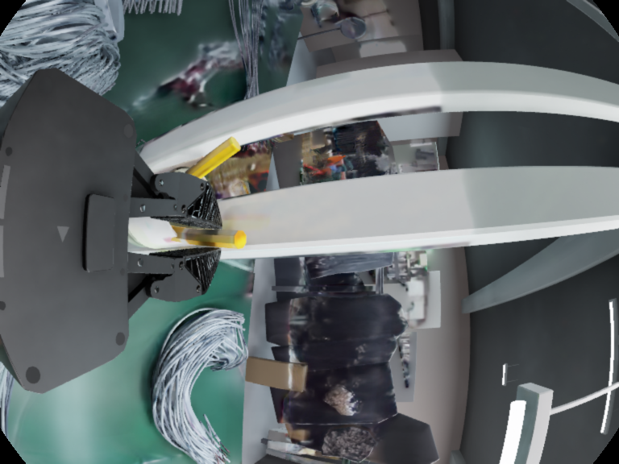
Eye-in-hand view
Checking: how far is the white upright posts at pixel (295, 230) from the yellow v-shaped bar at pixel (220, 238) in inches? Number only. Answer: 2.6
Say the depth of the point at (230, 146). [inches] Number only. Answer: 7.3
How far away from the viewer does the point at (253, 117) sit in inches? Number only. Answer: 10.7
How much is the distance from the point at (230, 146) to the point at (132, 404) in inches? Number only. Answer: 22.8
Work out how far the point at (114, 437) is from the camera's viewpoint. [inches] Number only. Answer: 11.2
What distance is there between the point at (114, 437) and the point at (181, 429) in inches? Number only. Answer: 6.4
